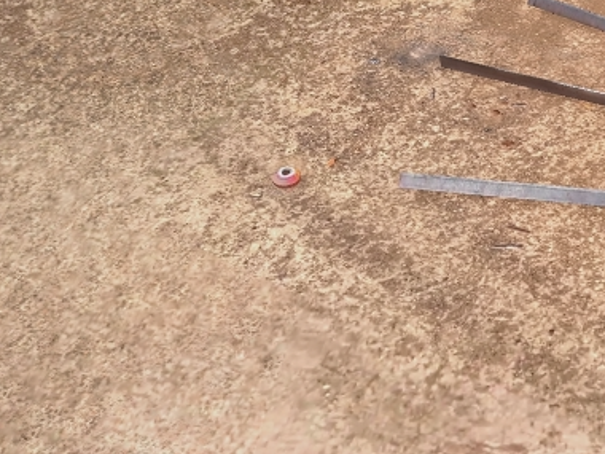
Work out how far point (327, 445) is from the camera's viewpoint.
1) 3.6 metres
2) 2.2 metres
2) 2.2 metres
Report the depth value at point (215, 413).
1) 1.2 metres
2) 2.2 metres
2) 2.2 metres
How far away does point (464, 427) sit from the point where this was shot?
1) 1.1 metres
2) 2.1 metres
2) 2.1 metres
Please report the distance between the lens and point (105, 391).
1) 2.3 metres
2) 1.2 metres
1) 2.3 metres
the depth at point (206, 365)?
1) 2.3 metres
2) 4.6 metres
1) 2.3 metres
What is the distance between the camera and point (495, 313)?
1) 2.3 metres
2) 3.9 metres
1) 2.3 metres
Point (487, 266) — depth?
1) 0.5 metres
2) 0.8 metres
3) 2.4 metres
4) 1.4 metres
3) 2.4 metres
